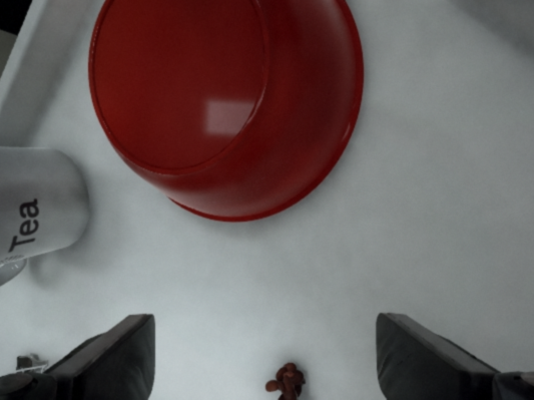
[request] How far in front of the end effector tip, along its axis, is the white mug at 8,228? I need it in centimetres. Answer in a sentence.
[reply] The gripper's remaining advance to be level with the white mug at 8,228 is 9.5 cm.
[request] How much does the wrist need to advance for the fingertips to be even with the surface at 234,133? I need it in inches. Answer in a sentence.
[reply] In the gripper's forward direction, the gap from the tips to the surface at 234,133 measures 1.4 in.
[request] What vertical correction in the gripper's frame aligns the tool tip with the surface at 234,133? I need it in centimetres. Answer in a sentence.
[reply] The gripper's vertical error to the surface at 234,133, expressed in its own frame, is 7.4 cm up.
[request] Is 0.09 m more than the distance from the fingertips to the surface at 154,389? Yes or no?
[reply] no
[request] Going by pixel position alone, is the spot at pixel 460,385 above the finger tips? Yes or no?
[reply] No.
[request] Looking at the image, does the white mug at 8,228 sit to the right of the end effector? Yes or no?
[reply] no
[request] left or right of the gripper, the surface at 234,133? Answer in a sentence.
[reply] Compared with the jaws, the surface at 234,133 is off to the left.
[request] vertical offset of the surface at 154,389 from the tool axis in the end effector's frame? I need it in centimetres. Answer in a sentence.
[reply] In the gripper's own frame, the vertical correction needed to align with the surface at 154,389 is 9.6 cm down.
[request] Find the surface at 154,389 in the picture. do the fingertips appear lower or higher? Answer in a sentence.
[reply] In the picture, the fingertips appear higher than the surface at 154,389.
